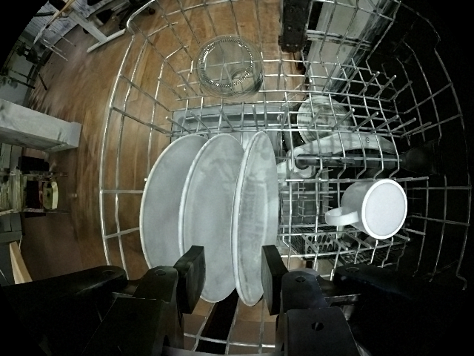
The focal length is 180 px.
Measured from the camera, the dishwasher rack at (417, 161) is 217mm away.
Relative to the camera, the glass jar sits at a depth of 157mm.
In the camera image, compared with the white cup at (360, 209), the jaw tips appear lower.
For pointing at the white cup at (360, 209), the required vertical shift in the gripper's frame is up.
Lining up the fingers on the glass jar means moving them 13mm left and 152mm up.
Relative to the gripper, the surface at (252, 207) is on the right.
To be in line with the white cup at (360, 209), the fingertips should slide 162mm right.
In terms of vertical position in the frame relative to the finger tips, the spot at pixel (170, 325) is further down.
